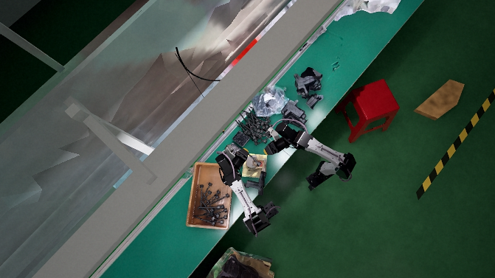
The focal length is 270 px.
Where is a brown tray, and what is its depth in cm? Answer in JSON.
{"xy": [201, 176], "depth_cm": 171.1}
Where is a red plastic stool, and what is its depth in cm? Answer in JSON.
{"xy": [373, 94], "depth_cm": 207.1}
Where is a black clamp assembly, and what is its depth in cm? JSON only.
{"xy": [260, 190], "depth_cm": 161.3}
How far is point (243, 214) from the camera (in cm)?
234.2
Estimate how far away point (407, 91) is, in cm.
253.2
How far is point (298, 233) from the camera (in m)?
2.263
